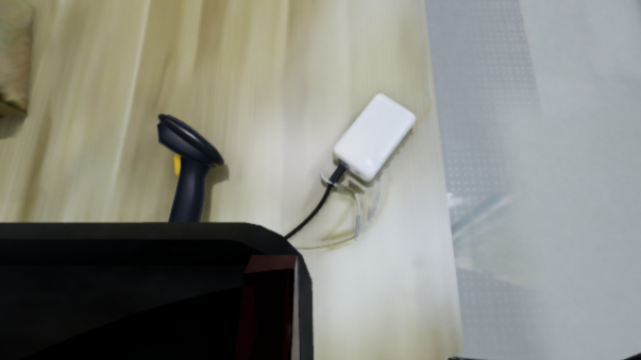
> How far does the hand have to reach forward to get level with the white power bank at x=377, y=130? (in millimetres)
It's 320 mm.
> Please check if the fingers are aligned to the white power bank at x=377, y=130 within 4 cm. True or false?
False
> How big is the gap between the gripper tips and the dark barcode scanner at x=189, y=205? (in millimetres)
Close to 303 mm.
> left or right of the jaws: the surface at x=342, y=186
For the surface at x=342, y=186, it's right.
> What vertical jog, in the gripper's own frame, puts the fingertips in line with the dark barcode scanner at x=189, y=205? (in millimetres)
Shift 27 mm down.
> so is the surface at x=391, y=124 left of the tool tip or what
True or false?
False
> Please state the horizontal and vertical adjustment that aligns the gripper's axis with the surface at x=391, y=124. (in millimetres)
The gripper should go 84 mm right and 62 mm up.
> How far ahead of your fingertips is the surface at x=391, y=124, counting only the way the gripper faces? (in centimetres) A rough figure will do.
32 cm in the pointing direction.
